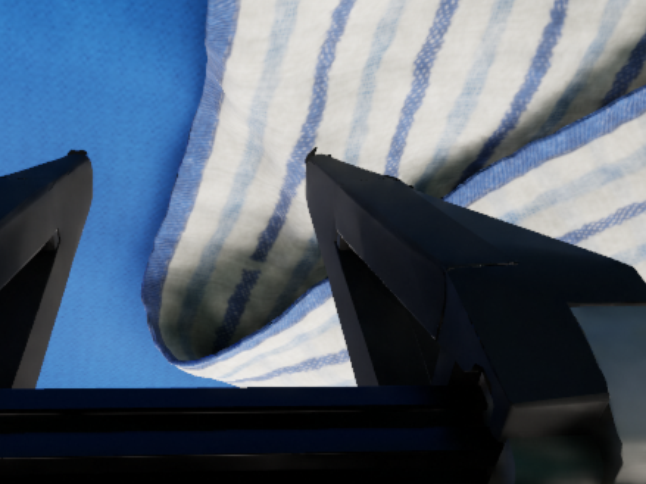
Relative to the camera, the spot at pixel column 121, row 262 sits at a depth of 0.214m.
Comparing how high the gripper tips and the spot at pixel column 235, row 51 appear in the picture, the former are lower.
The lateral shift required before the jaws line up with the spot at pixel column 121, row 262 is 0.024m to the left.
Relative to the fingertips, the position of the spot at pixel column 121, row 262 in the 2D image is lower.
